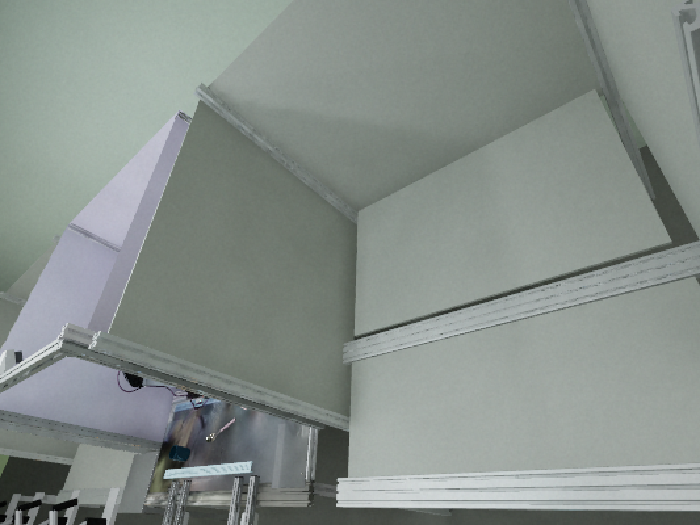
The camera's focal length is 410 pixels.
Tell me the distance from the camera to the surface at (16,343).
=> About 198 centimetres
What is the depth value of the surface at (101,370)?
=> About 224 centimetres
In this picture, how far from the camera is the surface at (273,473)?
=> About 169 centimetres
How far is the surface at (172,410) from me, looking through this camera?
=> About 244 centimetres
